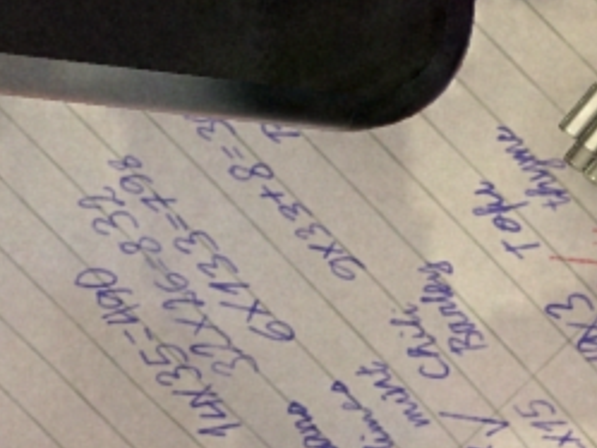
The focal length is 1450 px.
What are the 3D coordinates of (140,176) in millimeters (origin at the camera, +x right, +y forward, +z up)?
(-22, 202, 7)

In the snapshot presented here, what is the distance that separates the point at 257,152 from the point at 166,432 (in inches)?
1.62

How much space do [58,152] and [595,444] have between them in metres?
0.085

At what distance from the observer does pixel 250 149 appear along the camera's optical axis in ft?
0.666

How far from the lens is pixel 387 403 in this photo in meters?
0.200

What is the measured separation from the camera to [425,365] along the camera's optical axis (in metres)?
0.201

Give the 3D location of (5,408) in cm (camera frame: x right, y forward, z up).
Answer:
(-4.1, 20.1, -2.6)

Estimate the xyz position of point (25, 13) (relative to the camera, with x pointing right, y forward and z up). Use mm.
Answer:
(-20, 107, 16)

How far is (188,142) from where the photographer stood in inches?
7.99

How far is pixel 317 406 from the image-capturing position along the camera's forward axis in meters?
0.199

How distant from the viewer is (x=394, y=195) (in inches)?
8.00

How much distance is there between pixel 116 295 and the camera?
201mm

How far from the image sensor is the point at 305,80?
111mm

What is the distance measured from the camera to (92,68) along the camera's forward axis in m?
0.108

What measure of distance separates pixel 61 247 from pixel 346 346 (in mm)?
42
